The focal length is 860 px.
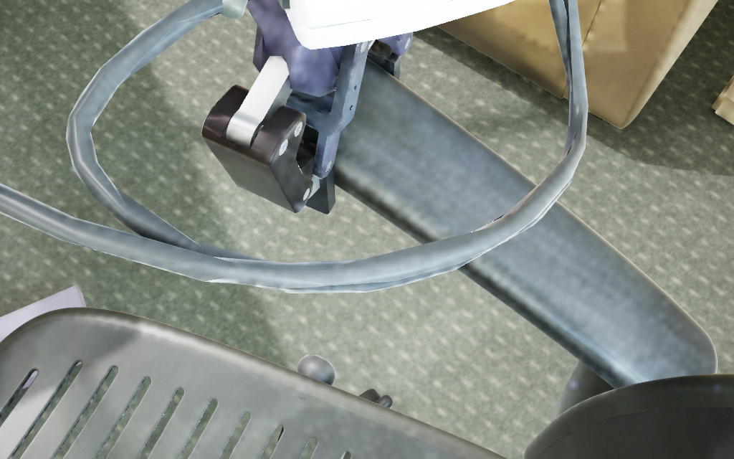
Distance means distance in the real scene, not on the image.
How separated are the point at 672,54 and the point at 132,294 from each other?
77.2cm

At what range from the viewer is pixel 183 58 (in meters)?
1.32

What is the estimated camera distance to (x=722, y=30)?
1.37m

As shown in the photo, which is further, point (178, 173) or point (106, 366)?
point (178, 173)

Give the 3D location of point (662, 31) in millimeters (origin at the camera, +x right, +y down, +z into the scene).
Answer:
(346, -231, 1003)

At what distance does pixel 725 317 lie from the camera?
3.797 ft

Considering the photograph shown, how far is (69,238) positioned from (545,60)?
3.451ft

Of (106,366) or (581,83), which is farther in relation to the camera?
(106,366)

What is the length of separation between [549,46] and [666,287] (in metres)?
0.36

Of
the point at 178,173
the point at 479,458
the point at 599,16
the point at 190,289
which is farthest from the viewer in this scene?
the point at 178,173

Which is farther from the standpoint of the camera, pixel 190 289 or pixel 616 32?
pixel 190 289

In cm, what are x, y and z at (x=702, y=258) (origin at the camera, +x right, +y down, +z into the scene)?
(46.8, 4.0, 119.4)

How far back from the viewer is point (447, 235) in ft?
1.19

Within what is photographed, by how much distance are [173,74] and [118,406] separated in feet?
2.58

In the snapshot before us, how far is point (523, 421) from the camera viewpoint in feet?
3.58

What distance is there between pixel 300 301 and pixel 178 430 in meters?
0.54

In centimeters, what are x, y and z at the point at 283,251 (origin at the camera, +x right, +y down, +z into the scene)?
(-11.6, 3.0, 118.7)

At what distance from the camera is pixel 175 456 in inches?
24.24

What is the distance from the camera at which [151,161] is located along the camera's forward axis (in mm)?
1244

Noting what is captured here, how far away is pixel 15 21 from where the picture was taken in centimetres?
134.8

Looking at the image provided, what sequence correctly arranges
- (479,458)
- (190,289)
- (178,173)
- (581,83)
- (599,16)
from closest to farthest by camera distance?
(581,83), (479,458), (599,16), (190,289), (178,173)

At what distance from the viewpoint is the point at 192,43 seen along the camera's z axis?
1.34m

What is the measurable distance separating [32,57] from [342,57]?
3.796 feet
